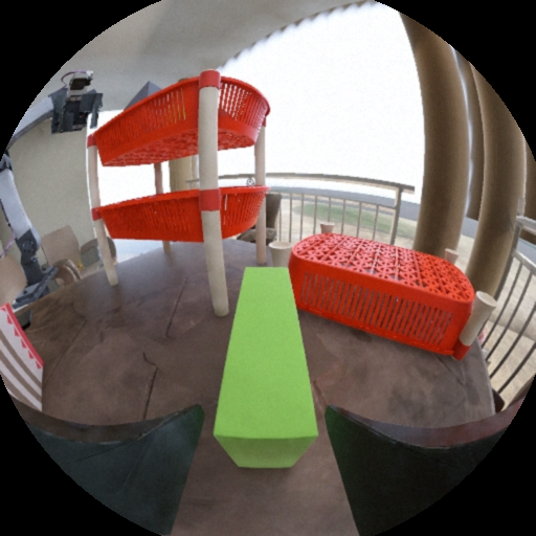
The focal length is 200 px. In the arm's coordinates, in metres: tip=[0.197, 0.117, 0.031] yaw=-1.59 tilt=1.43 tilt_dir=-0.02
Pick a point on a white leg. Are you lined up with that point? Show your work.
White leg: at (111, 270)
Spot straight below the gripper: (265, 437)
Offset right in the image ~ -0.308 m
Offset up in the image ~ 0.232 m
Image right, in the arm's axes = (cos(yaw), sin(yaw)) = (cos(-1.59), sin(-1.59)) = (-0.019, -1.000)
Image up, in the arm's axes = (-sin(yaw), cos(yaw)) = (1.000, -0.019)
Move = offset right * image right + offset up * image up = -0.308 * (-0.019, -1.000) + 0.232 * (1.000, -0.019) = (0.238, 0.304) m
Goal = tip + move = (0.197, 0.117) + (0.238, 0.304) = (0.435, 0.421) m
Distance to move = sqrt(0.238**2 + 0.304**2) = 0.386 m
Lined up (within 0.02 m)? 0.386 >= 0.02, so no
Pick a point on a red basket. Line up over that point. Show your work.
Red basket: at (465, 315)
Spot straight below the gripper: (265, 437)
Offset right in the image ~ 0.232 m
Offset up in the image ~ 0.058 m
Image right, in the arm's axes = (cos(yaw), sin(yaw)) = (cos(-1.59), sin(-1.59)) = (-0.019, -1.000)
Image up, in the arm's axes = (-sin(yaw), cos(yaw)) = (1.000, -0.019)
Move = offset right * image right + offset up * image up = 0.232 * (-0.019, -1.000) + 0.058 * (1.000, -0.019) = (0.054, -0.233) m
Goal = tip + move = (0.197, 0.117) + (0.054, -0.233) = (0.251, -0.116) m
Distance to move = sqrt(0.054**2 + (-0.233)**2) = 0.239 m
Already lined up (within 0.02 m)? 0.239 >= 0.02, so no
